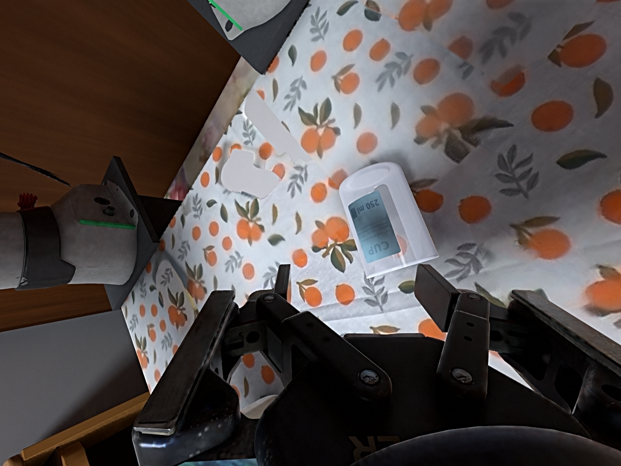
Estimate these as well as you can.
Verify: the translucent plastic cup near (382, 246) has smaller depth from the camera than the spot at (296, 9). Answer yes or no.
Yes
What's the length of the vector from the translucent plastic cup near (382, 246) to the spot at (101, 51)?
31.3 inches
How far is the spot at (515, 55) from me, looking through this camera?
7.7 inches
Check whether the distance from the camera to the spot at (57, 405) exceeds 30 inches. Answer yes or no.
Yes
